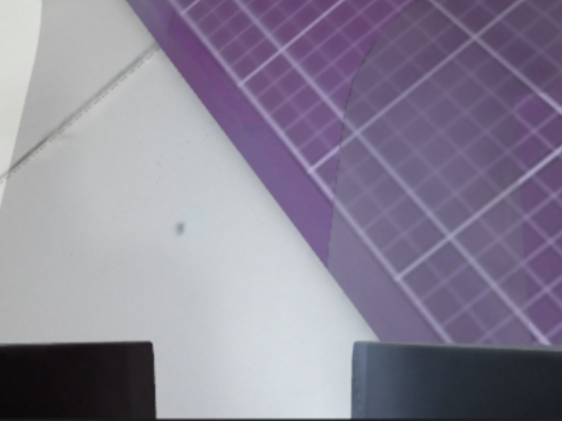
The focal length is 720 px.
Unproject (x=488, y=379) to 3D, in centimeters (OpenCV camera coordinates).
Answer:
(1.2, 1.0, 4.2)

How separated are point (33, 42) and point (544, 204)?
240mm

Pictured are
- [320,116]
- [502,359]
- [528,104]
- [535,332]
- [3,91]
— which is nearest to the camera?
[502,359]

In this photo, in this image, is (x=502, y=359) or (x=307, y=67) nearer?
(x=502, y=359)

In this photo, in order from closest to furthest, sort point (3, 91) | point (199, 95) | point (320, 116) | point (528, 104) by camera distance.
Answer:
point (528, 104)
point (320, 116)
point (199, 95)
point (3, 91)

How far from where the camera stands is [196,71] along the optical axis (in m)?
0.282

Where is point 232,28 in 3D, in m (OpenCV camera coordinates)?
(-0.019, -0.072, 0.284)

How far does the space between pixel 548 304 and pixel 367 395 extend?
13.3cm

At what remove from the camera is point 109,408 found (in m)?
0.076

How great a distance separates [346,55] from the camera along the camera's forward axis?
258 mm

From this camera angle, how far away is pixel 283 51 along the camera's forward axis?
270 millimetres

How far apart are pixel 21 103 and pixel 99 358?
0.273m

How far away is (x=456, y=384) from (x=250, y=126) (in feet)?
0.718

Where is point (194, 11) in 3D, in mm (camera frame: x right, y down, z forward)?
(-36, -82, 296)

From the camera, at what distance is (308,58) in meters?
0.264

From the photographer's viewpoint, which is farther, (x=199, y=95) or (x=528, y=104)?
(x=199, y=95)

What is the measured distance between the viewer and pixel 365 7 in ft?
0.863

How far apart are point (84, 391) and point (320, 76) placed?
20.4 centimetres

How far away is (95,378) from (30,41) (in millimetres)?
296

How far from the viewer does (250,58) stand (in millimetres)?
274

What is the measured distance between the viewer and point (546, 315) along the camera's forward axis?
0.198 m

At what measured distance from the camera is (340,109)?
0.820 feet

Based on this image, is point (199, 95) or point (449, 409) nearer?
point (449, 409)
